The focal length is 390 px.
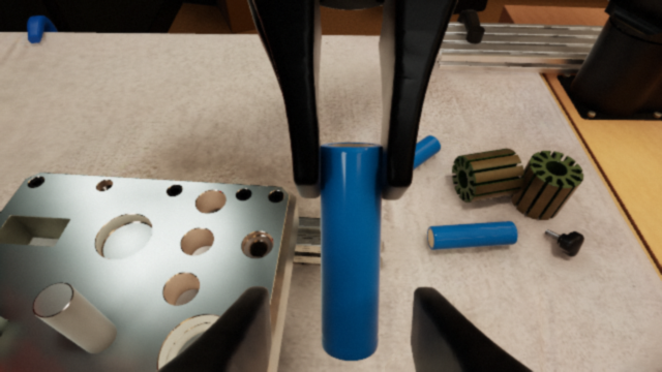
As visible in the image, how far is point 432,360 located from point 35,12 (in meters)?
1.403

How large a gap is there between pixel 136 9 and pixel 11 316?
1.777 meters

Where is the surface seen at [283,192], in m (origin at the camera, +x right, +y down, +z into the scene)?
(-0.031, 0.004, 0.260)

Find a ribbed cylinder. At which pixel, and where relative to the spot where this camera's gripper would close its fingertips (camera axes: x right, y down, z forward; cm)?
(478, 185), offset (11.4, -3.8, 19.6)

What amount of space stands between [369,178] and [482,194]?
0.776 feet

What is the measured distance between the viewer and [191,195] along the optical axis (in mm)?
258

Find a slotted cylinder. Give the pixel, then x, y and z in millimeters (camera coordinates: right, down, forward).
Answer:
(546, 197), at (168, 9, 307)

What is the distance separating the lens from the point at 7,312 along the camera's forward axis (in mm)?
207

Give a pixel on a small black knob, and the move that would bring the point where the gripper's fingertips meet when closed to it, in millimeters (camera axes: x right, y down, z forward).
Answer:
[575, 244], offset (179, 6, 178)

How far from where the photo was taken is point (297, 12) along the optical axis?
10.6 centimetres

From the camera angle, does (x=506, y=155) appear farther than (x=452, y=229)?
Yes

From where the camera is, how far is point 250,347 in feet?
0.303

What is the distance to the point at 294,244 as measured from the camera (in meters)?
0.266

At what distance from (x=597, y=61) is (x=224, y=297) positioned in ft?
1.393

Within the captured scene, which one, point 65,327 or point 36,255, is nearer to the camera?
point 65,327

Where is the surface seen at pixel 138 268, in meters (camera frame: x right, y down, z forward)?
(-0.109, 0.047, 0.224)

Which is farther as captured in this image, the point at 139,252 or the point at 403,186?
the point at 139,252

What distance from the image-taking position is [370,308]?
0.388 feet

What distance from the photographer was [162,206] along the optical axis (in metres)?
0.252

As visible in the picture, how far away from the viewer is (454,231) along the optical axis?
0.297m
